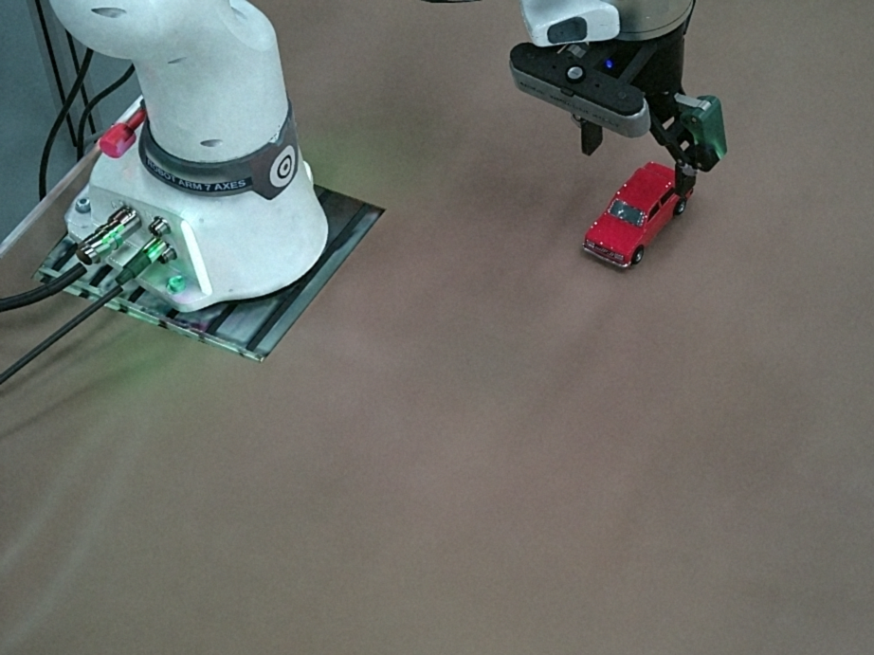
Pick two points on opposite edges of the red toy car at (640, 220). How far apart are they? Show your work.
Real size ~ 4.9 cm
Edges: (613, 196), (656, 234)
Size in pixels = sqrt((656 - 613)**2 + (234 - 196)**2) = 57 px
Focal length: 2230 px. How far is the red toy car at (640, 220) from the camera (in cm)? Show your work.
Depth = focal length * real size / size in pixels = 2230 * 4.9 / 57 = 191.7 cm
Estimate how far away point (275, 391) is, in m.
1.79
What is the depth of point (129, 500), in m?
1.73
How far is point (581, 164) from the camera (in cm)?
194.0
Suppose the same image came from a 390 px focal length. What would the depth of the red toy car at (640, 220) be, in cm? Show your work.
Depth = focal length * real size / size in pixels = 390 * 4.9 / 57 = 33.5 cm
